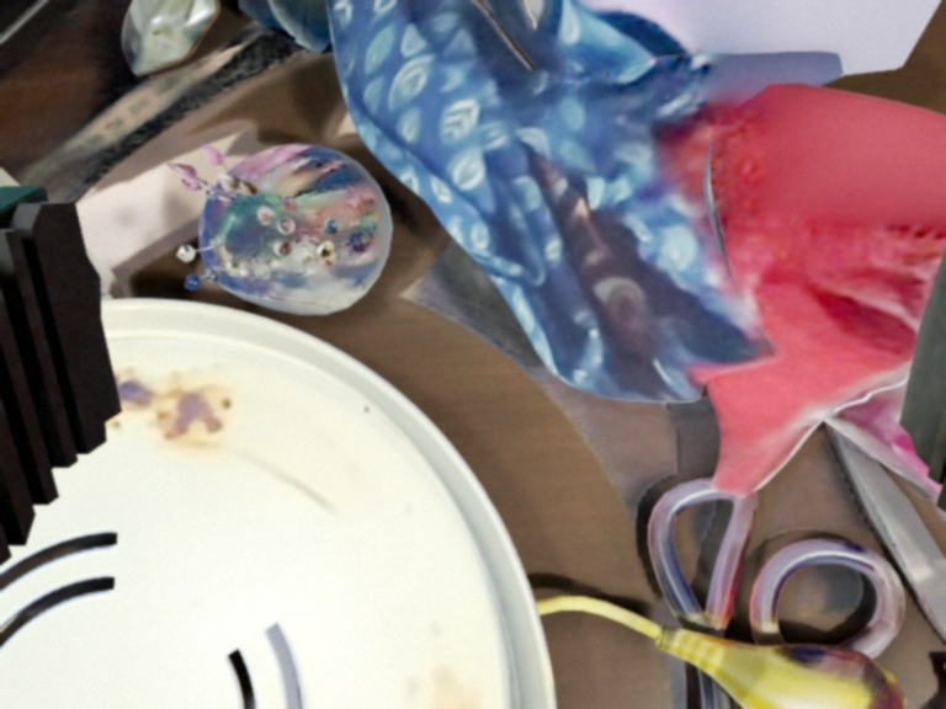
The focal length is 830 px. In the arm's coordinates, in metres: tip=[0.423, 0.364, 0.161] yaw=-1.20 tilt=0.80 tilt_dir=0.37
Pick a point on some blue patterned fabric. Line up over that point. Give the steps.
Blue patterned fabric: pixel (553, 177)
Going straight down, the gripper lands at: (493, 534)
Offset right in the image ≈ 0.018 m
Offset up in the image ≈ 0.116 m
Image right, in the arm's axes = (cos(yaw), sin(yaw)) = (cos(-1.20), sin(-1.20)) = (0.362, -0.932)
Image up, in the arm's axes = (-sin(yaw), cos(yaw)) = (0.932, 0.362)
Move = offset right * image right + offset up * image up = 0.018 * (0.362, -0.932) + 0.116 * (0.932, 0.362) = (0.115, 0.025) m
Goal = tip + move = (0.423, 0.364) + (0.115, 0.025) = (0.538, 0.389) m
Distance to move = sqrt(0.115^2 + 0.025^2) = 0.118 m
Lined up to begin with (within 0.02 m)? 0.118 >= 0.02, so no
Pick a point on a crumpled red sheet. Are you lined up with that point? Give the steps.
Crumpled red sheet: pixel (836, 303)
Going straight down, the gripper lands at: (493, 534)
Offset right in the image ≈ 0.109 m
Offset up in the image ≈ 0.073 m
Image right, in the arm's axes = (cos(yaw), sin(yaw)) = (cos(-1.20), sin(-1.20)) = (0.362, -0.932)
Image up, in the arm's axes = (-sin(yaw), cos(yaw)) = (0.932, 0.362)
Move = offset right * image right + offset up * image up = 0.109 * (0.362, -0.932) + 0.073 * (0.932, 0.362) = (0.107, -0.075) m
Goal = tip + move = (0.423, 0.364) + (0.107, -0.075) = (0.530, 0.289) m
Distance to move = sqrt(0.107^2 + (-0.075)^2) = 0.131 m
Lined up (within 0.02 m)? 0.131 >= 0.02, so no
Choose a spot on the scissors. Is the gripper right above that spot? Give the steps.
Scissors: pixel (719, 600)
Going straight down, the gripper lands at: (493, 534)
Offset right in the image ≈ 0.078 m
Offset up in the image ≈ -0.017 m
Image right, in the arm's axes = (cos(yaw), sin(yaw)) = (cos(-1.20), sin(-1.20)) = (0.362, -0.932)
Image up, in the arm's axes = (-sin(yaw), cos(yaw)) = (0.932, 0.362)
Move = offset right * image right + offset up * image up = 0.078 * (0.362, -0.932) + (-0.017) * (0.932, 0.362) = (0.012, -0.079) m
Goal = tip + move = (0.423, 0.364) + (0.012, -0.079) = (0.435, 0.285) m
Distance to move = sqrt(0.012^2 + (-0.079)^2) = 0.080 m
Lined up (within 0.02 m)? 0.080 >= 0.02, so no
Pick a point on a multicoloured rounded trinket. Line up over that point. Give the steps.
Multicoloured rounded trinket: pixel (308, 211)
Going straight down, the gripper lands at: (493, 534)
Offset right in the image ≈ -0.069 m
Offset up in the image ≈ 0.112 m
Image right, in the arm's axes = (cos(yaw), sin(yaw)) = (cos(-1.20), sin(-1.20)) = (0.362, -0.932)
Image up, in the arm's axes = (-sin(yaw), cos(yaw)) = (0.932, 0.362)
Move = offset right * image right + offset up * image up = -0.069 * (0.362, -0.932) + 0.112 * (0.932, 0.362) = (0.079, 0.105) m
Goal = tip + move = (0.423, 0.364) + (0.079, 0.105) = (0.502, 0.469) m
Distance to move = sqrt(0.079^2 + 0.105^2) = 0.131 m
Lined up to begin with (within 0.02 m)? 0.131 >= 0.02, so no
